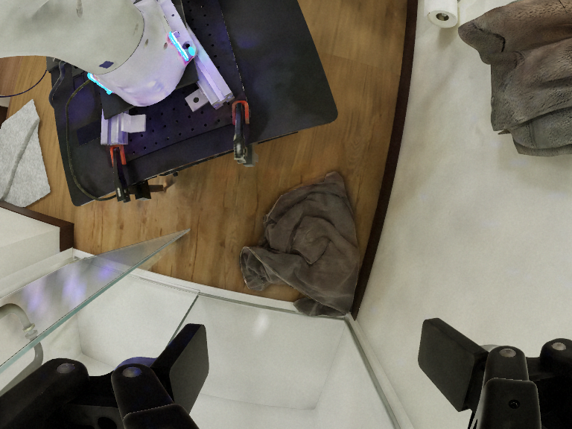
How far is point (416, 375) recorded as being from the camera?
26.06 inches

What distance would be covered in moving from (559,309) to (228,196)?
4.005ft

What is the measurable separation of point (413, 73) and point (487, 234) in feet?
2.791

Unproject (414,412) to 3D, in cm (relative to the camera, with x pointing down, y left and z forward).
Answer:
(55.5, -36.1, 60.2)

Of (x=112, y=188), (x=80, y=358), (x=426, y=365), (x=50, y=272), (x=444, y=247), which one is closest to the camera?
(x=426, y=365)

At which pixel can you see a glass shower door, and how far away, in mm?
[22,317], 334 mm

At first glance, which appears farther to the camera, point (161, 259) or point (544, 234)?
point (161, 259)

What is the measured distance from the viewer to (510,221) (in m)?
0.469

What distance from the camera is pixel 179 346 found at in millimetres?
77

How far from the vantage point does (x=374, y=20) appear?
1.147 meters

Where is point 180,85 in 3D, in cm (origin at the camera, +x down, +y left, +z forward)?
(-21.7, 17.7, 41.9)

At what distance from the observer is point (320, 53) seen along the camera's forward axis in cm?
117.0

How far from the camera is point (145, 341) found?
4.434ft

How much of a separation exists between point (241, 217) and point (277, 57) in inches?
34.16

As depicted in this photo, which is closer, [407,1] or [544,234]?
[544,234]

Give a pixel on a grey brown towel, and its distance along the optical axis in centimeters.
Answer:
[294,246], 119.4 centimeters

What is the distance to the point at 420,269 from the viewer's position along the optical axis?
2.662 ft

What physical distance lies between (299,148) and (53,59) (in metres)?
1.005

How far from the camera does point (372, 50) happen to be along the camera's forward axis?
1173 millimetres
